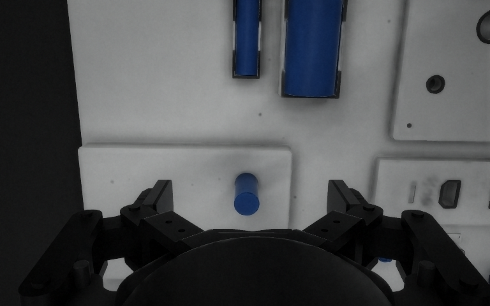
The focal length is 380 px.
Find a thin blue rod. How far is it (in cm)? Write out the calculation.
Pixel: (249, 49)
Edges: (236, 37), (258, 37)
Size in pixels = 258 − 236 = 22 px
Physical size ≈ 1.4 cm
Distance = focal length × physical size / size in pixels = 380 × 1.4 / 22 = 24.2 cm
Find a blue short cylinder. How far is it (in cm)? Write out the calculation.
Pixel: (246, 189)
Edges: (234, 194), (258, 194)
Size in pixels = 258 − 234 = 24 px
Physical size ≈ 1.5 cm
Distance = focal length × physical size / size in pixels = 380 × 1.5 / 24 = 23.8 cm
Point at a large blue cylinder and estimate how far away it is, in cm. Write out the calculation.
Pixel: (315, 62)
Edges: (285, 45), (338, 49)
Size in pixels = √((338 − 285)² + (49 − 45)²) = 53 px
Physical size ≈ 3.2 cm
Distance = focal length × physical size / size in pixels = 380 × 3.2 / 53 = 22.9 cm
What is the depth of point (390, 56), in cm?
26.0
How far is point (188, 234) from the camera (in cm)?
12.9
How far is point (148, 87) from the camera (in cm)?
26.5
